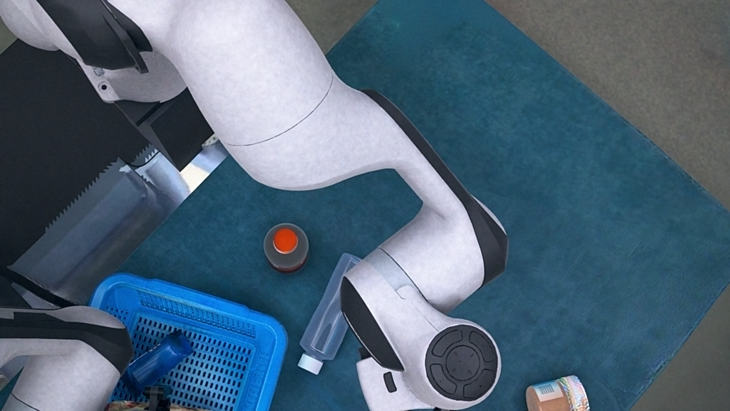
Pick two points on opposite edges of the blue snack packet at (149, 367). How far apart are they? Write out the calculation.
Physical size ≈ 10.7 cm
Edge pixels: (126, 386), (185, 338)
Size in pixels = √((185 − 126)² + (386 − 338)²) = 76 px
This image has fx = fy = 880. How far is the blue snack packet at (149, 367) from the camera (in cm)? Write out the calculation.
Distance from the camera = focal length × physical size ÷ size in pixels = 880 × 10.7 ÷ 76 = 123.9 cm
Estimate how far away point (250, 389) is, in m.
1.268
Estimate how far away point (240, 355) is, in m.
1.270
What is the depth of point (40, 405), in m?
0.900
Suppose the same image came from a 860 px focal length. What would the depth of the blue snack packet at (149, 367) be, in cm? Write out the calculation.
Distance from the camera = focal length × physical size ÷ size in pixels = 860 × 10.7 ÷ 76 = 121.1 cm
